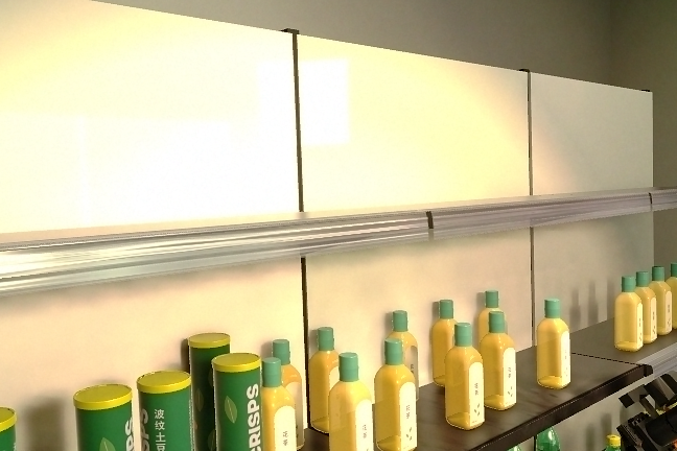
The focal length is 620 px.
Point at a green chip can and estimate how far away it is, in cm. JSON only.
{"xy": [248, 421], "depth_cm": 87.8}
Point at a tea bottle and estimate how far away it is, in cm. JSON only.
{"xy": [494, 351], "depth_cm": 128.4}
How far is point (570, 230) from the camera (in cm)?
190.1
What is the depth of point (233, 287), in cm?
112.2
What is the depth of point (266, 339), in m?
1.173
